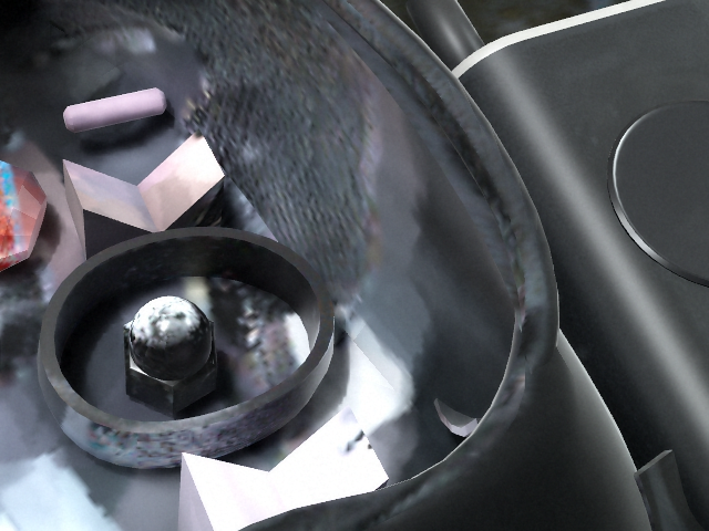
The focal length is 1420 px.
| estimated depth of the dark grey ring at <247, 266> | 301 millimeters |
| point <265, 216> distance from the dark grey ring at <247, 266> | 14 millimeters |
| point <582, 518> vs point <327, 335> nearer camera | point <582, 518> |
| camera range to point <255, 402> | 274 millimeters |
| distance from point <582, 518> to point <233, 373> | 109 millimeters |
